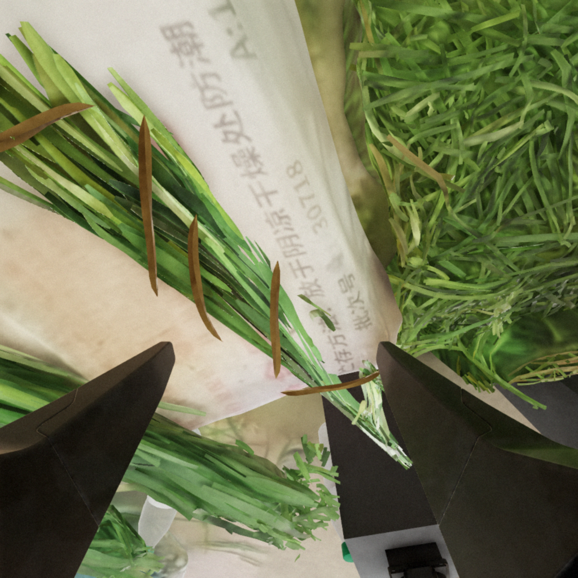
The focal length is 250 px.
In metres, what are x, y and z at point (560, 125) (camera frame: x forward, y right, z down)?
(0.218, 0.232, -0.140)

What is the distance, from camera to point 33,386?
0.161 metres

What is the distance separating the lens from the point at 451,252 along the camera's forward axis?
0.843 ft

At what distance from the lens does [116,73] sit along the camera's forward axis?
99 mm

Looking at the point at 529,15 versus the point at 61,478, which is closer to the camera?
the point at 61,478

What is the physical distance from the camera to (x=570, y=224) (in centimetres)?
22.7

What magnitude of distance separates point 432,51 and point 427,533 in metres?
0.503

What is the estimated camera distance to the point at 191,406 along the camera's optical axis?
7.91 inches

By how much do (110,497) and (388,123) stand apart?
0.304 metres

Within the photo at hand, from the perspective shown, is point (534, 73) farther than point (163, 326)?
Yes

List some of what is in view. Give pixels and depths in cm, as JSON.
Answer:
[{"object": "brown wilted leaf", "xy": [194, 247], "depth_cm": 12.0}]

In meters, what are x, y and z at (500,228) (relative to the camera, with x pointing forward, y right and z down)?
(0.243, 0.202, -0.058)

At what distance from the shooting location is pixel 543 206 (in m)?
0.239

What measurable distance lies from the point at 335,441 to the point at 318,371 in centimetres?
27.7

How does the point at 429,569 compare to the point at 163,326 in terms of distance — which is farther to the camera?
the point at 429,569

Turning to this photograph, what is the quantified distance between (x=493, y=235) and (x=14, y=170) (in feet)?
1.071

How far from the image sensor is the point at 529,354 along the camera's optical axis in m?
0.345

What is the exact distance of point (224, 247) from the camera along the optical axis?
142mm
